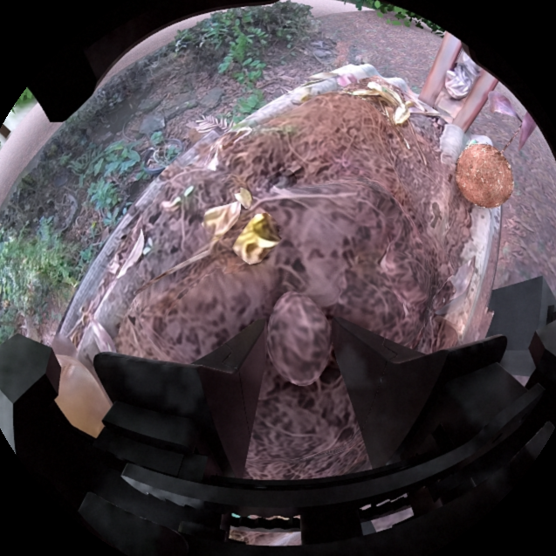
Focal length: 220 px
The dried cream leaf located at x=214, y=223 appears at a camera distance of 7 inches.
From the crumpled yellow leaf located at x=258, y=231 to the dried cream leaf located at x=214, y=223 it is 2 inches.
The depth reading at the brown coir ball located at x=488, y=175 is 5 inches.
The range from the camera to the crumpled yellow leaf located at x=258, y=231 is 6 inches.
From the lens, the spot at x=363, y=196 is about 5 inches away.
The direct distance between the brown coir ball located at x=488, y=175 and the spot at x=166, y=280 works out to 13 inches.
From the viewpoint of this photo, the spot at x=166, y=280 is 6 inches away.
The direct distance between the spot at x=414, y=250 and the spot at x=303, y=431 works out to 5 inches.
